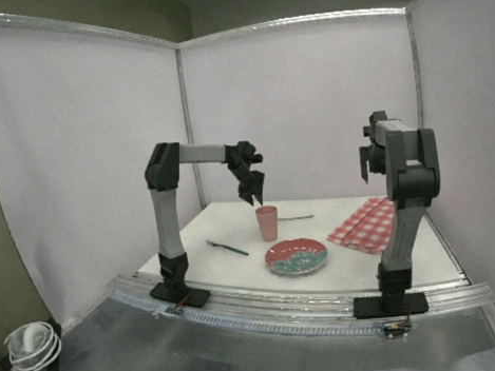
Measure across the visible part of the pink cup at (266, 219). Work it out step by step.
True size ~ 14.3 cm
Opposite edges: (266, 205), (266, 241)
Apparent size = 241 - 205 = 36 px
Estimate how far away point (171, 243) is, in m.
0.682
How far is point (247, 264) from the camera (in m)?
0.881
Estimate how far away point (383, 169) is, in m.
0.757
